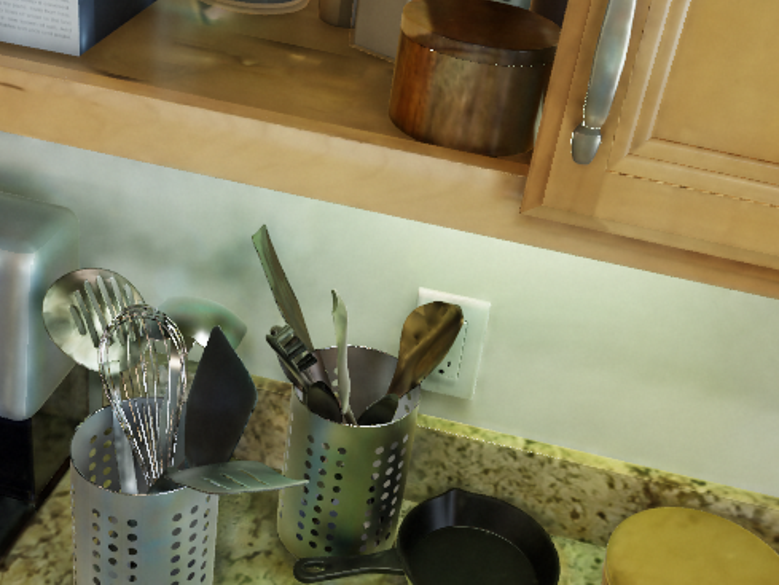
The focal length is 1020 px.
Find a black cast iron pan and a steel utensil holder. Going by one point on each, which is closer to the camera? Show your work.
Black cast iron pan: pixel (470, 525), depth ≈ 103.5 cm
Steel utensil holder: pixel (338, 530), depth ≈ 93.4 cm
Compare the depths: 93.4 < 103.5
Answer: steel utensil holder
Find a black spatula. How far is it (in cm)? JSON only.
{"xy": [215, 404], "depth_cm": 77.2}
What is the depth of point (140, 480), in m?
0.914
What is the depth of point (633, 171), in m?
0.523
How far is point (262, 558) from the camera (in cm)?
96.5
